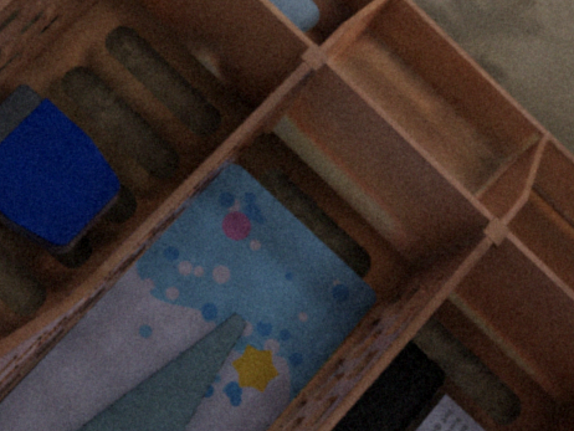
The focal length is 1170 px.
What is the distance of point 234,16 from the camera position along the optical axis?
15.65 inches

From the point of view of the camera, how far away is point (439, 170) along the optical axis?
14.75 inches

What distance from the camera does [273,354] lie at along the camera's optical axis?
1.392ft

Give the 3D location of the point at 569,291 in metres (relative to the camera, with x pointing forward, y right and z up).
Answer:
(0.376, 0.090, -0.024)

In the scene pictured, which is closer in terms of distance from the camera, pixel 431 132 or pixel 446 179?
pixel 446 179

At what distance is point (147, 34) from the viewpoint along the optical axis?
452 millimetres

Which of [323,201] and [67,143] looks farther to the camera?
[323,201]

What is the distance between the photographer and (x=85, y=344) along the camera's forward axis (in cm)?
40.8

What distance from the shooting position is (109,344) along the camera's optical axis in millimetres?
410

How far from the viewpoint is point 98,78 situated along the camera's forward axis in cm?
45.0

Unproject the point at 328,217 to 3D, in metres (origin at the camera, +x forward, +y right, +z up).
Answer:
(0.459, 0.016, -0.001)

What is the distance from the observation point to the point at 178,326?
418mm

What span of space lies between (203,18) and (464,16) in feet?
0.411

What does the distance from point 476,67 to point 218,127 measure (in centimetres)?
10.2

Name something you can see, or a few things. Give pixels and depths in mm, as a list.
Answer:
- small blue box [47, 183]: 412 mm

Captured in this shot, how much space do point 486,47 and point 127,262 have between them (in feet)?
0.605

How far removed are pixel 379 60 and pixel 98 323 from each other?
0.514 ft
